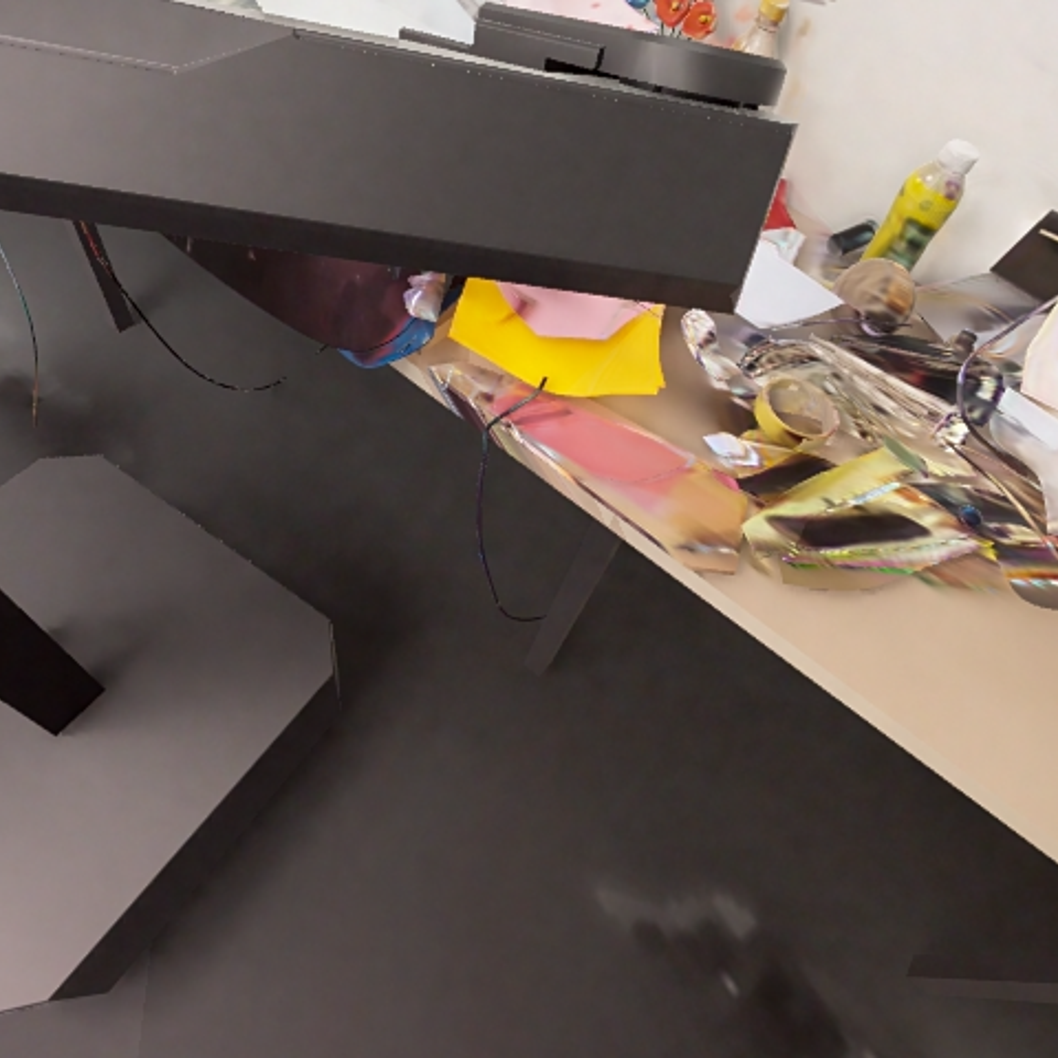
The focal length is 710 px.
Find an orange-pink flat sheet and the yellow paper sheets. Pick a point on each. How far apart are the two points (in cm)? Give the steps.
Orange-pink flat sheet: pixel (708, 512), depth ~ 68.3 cm
Yellow paper sheets: pixel (490, 316), depth ~ 71.3 cm
Difference across the image ~ 29.0 cm
Depth difference = 71.3 - 68.3 = 3.0 cm
Straight-line distance = sqrt(difference across the image**2 + depth difference**2) = sqrt(29.0**2 + 3.0**2) = 29.2 cm
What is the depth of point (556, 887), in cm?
118.5
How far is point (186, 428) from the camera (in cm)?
151.2
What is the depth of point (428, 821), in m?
1.203
